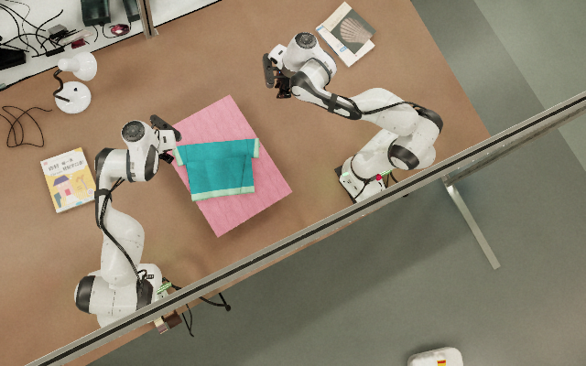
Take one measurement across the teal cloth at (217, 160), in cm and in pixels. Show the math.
True span ≈ 23.1 cm
Endpoints: (215, 141), (221, 196)
Span in the image = √((221 - 215)² + (196 - 141)²) = 55 px
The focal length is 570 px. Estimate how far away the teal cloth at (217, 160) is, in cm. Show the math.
Depth = focal length · true span / span in the image = 570 · 23.1 / 55 = 239.4 cm
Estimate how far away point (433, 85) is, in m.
2.689
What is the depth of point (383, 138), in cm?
215.9
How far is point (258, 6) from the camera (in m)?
2.649
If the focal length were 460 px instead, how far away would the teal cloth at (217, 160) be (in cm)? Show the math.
Depth = focal length · true span / span in the image = 460 · 23.1 / 55 = 193.2 cm
